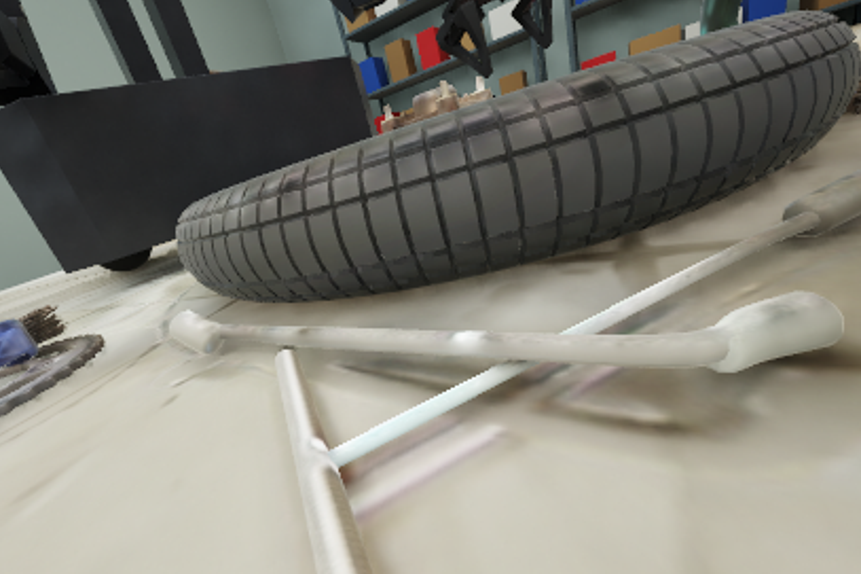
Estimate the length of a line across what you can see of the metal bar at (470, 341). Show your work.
Real size ~ 24.9 cm
Opposite edges: (194, 351), (843, 328)
Apparent size = sqrt((843 - 194)**2 + (351 - 328)**2) = 649 px
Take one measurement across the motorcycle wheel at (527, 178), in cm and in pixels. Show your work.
Real size ~ 7.7 cm
Opposite edges: (502, 95), (552, 257)
Apparent size = sqrt((552 - 502)**2 + (257 - 95)**2) = 170 px
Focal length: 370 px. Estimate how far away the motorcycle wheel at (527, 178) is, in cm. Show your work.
Distance from the camera = focal length * real size / apparent size = 370 * 7.7 / 170 = 16.8 cm
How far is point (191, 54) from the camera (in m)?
0.760
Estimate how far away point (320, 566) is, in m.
0.069
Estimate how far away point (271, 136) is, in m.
0.621
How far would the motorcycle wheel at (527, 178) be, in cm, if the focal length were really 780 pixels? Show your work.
Distance from the camera = focal length * real size / apparent size = 780 * 7.7 / 170 = 35.3 cm
